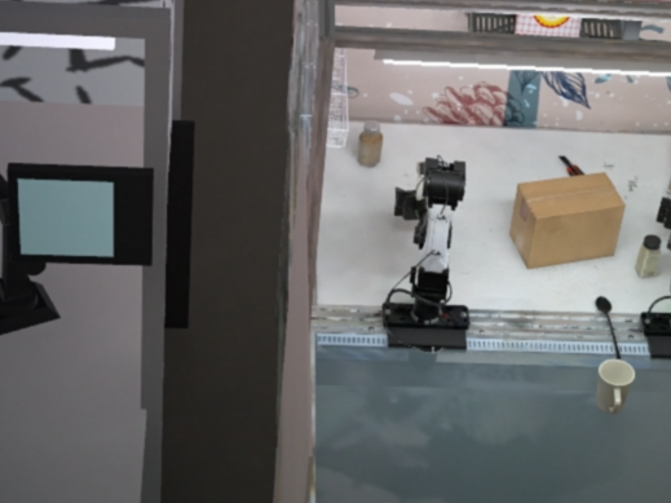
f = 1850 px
Would the brown cardboard box at [541, 237] make it through a 20 centimeters-wide passage? True or false?
False
